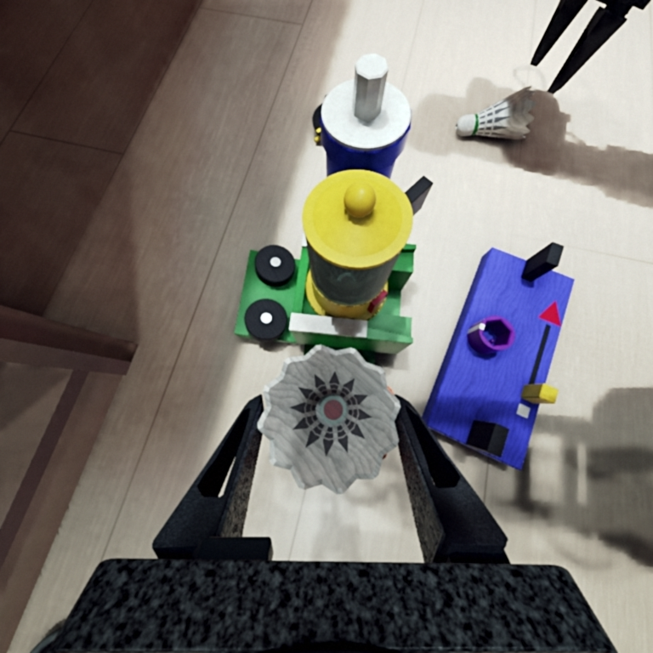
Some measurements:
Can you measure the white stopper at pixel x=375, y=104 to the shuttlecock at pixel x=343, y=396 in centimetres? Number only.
23.4
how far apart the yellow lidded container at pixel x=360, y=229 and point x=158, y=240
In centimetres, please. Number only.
34.7
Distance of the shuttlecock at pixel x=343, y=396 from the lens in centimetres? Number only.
18.9
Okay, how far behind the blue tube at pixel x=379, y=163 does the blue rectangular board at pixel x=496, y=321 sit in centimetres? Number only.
5.9
